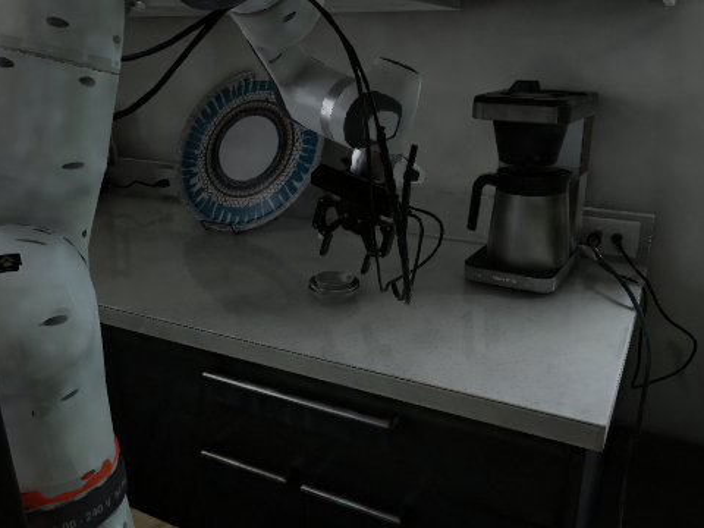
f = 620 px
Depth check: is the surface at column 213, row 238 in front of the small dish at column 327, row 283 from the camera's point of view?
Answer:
No.
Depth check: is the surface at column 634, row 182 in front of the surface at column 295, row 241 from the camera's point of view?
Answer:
Yes.
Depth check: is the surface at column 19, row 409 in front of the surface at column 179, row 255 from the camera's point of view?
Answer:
Yes.
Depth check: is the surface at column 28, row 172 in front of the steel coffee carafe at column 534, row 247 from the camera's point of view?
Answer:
Yes.
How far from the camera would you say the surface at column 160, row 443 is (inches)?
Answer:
About 45.7 inches.
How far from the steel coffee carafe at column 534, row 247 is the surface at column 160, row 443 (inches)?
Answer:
About 30.4 inches.
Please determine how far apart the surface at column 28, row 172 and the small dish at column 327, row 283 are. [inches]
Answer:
About 26.1 inches.
